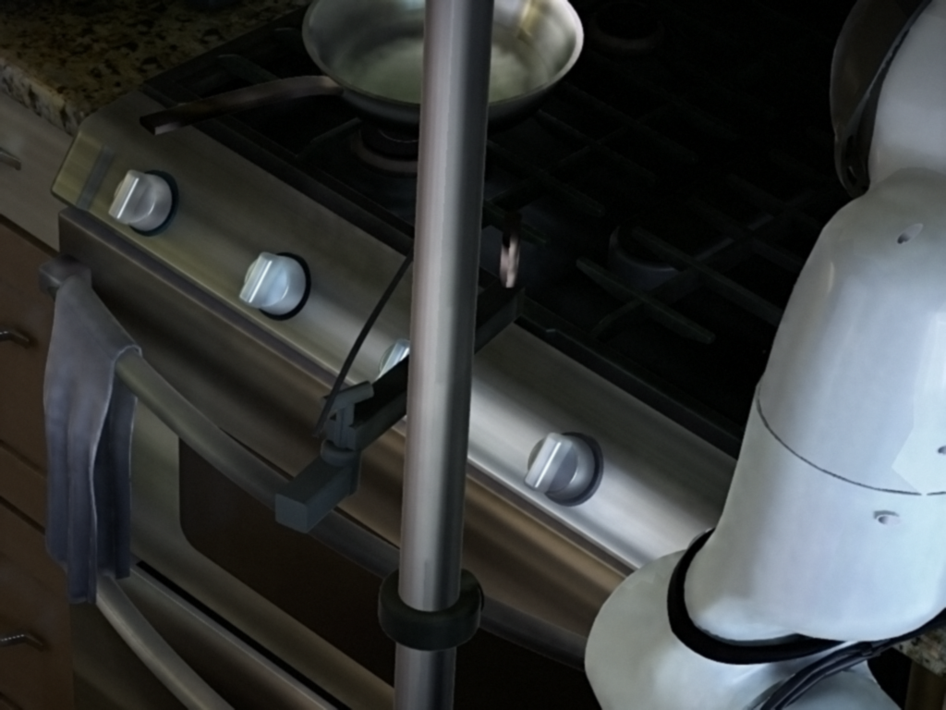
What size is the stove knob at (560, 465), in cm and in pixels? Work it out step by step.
Actual size ≈ 4.4 cm
Opposite edges: (529, 458), (592, 474)
Size in pixels = sqrt((592 - 529)^2 + (474 - 458)^2) = 65 px
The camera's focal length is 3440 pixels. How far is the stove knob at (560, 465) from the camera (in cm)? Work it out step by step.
Depth = focal length * actual size / size in pixels = 3440 * 4.4 / 65 = 232.9 cm
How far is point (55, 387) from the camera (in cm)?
259.6
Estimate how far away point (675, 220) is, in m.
2.529
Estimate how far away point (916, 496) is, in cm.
145.1
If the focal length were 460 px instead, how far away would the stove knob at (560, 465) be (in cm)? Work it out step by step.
Depth = focal length * actual size / size in pixels = 460 * 4.4 / 65 = 31.1 cm
